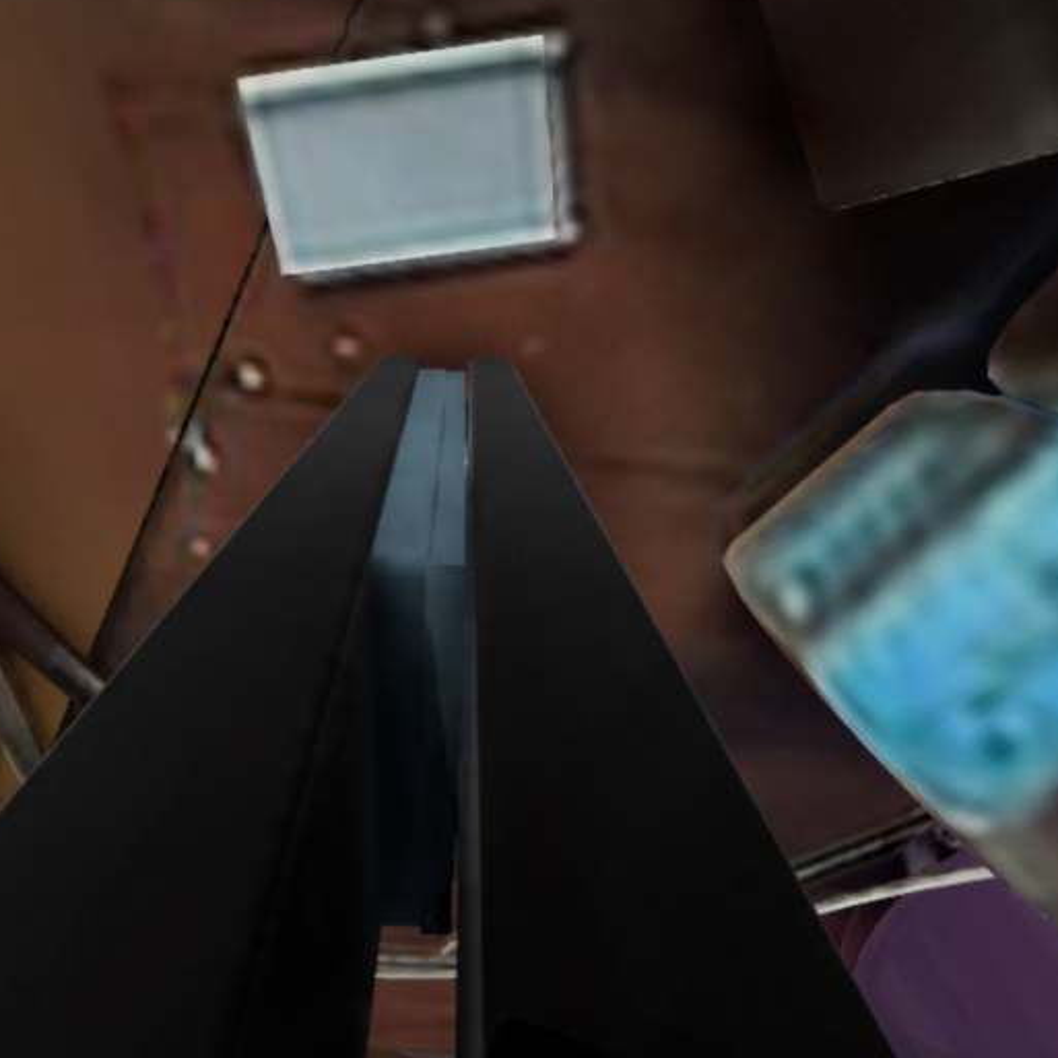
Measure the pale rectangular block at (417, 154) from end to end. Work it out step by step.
Real size ≈ 2.7 cm
Edges: (260, 178), (548, 136)
Apparent size = √((548 − 260)² + (178 − 136)²) = 291 px
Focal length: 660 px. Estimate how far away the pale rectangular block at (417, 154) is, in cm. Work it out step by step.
Distance from the camera = focal length × real size ÷ apparent size = 660 × 2.7 ÷ 291 = 6.1 cm
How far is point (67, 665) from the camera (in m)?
0.080
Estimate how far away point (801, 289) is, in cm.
6.8
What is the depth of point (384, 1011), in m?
0.112
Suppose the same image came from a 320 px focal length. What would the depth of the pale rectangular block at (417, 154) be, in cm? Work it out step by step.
Distance from the camera = focal length × real size ÷ apparent size = 320 × 2.7 ÷ 291 = 3.0 cm
